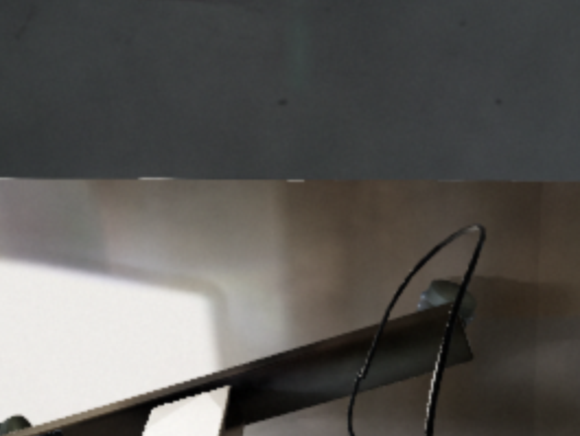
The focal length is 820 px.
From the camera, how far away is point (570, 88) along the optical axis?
1.046ft

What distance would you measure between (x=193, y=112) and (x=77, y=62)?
51mm

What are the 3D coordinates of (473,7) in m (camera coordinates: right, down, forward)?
(0.071, -0.081, 0.309)

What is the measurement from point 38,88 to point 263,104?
0.093 meters

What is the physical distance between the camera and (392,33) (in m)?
0.315

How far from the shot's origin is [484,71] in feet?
1.045

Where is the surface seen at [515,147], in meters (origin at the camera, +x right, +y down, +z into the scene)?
(0.091, -0.028, 0.329)

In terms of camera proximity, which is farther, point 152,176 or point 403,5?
point 152,176

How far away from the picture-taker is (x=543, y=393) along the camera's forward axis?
1073 mm

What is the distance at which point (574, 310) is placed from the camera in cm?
102.6

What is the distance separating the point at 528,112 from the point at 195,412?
2.376 ft

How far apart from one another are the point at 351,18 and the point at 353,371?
0.716 metres

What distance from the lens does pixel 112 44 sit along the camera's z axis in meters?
0.325

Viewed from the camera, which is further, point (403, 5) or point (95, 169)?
point (95, 169)

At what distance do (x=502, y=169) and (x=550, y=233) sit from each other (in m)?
0.696

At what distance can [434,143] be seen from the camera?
0.331 m

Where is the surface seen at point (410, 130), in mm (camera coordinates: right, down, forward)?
(49, -36, 330)

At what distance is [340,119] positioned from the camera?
330 millimetres

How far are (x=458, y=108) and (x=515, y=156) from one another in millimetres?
31

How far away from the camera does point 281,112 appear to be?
331 millimetres
